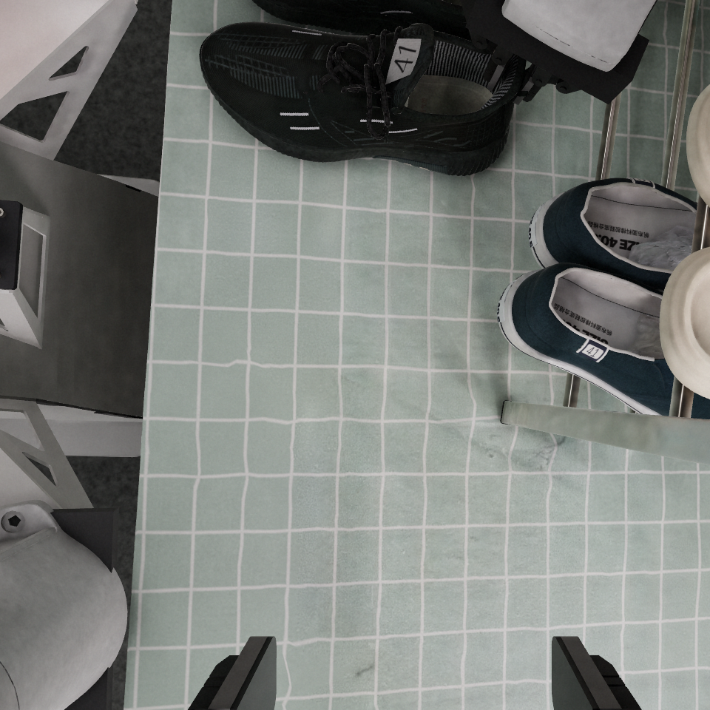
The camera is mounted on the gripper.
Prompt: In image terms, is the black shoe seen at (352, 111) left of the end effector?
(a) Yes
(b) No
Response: (a)

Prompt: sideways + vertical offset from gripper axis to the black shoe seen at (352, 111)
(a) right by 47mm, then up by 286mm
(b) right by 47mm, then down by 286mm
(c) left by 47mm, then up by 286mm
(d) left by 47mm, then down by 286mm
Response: (c)

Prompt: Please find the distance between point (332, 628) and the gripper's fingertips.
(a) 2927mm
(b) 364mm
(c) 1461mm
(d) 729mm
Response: (b)

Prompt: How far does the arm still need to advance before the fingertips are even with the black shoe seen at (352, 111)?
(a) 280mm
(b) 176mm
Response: (a)

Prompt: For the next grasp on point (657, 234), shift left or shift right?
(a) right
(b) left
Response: (a)

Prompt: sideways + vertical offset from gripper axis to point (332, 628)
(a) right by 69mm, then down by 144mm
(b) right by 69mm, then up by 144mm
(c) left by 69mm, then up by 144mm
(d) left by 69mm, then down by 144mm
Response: (d)

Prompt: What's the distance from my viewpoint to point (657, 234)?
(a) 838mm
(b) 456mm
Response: (b)

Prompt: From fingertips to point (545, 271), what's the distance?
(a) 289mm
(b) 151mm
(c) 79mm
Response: (a)

